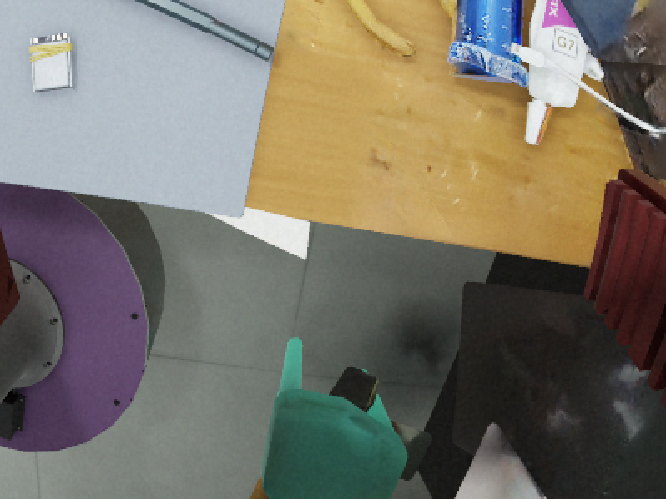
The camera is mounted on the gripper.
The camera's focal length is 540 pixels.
Depth to the silver battery located at (47, 72), please.

Maybe 255 mm.

Depth estimate for the blue cylinder located at (481, 27), please.

Looks like 269 mm.

Report the depth value at point (2, 262).

About 73 mm from the camera.

Tell me how far into the scene the precision screwdriver located at (194, 19) sits, measured from the camera.

Maybe 259 mm.

What's the camera's distance to point (90, 7)?

Close to 254 mm.

What is the depth value of point (69, 396)?

884 mm.

